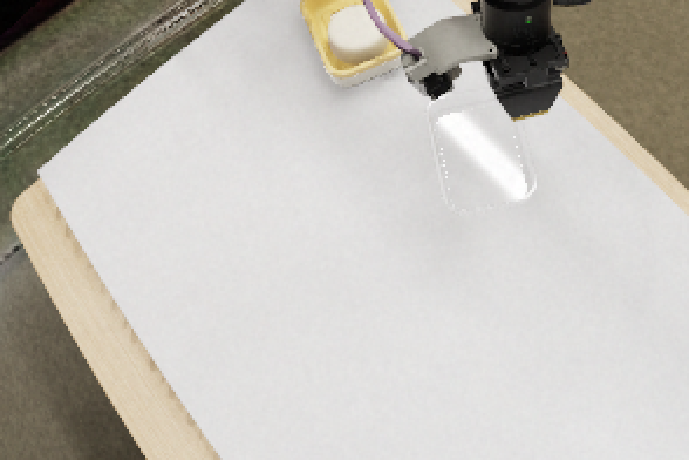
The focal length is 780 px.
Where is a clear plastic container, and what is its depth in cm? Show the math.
Pixel: (500, 179)
Endpoints: (433, 159), (527, 141)
Span in pixels = √((527 − 433)² + (159 − 141)²) = 96 px
Real span ≈ 9.6 cm
Distance from the camera = focal length × real span / span in pixels = 780 × 9.6 / 96 = 78.0 cm
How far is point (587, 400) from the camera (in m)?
0.678
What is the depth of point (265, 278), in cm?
77.0
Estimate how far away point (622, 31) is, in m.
1.529
